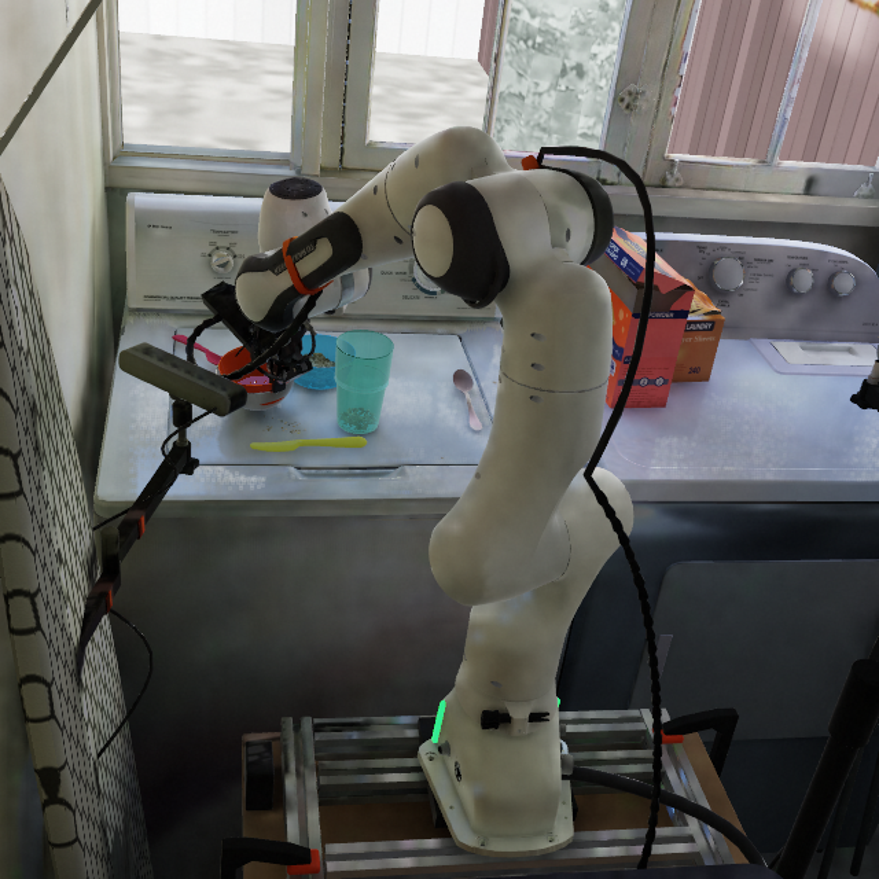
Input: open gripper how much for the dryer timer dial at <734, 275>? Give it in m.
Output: Approx. 0.07 m
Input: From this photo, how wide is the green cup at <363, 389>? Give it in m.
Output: Approx. 0.08 m
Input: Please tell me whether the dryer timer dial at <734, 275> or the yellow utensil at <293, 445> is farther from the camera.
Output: The dryer timer dial
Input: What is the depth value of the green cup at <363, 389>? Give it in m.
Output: Approx. 1.68 m
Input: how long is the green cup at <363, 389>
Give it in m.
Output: Approx. 0.16 m
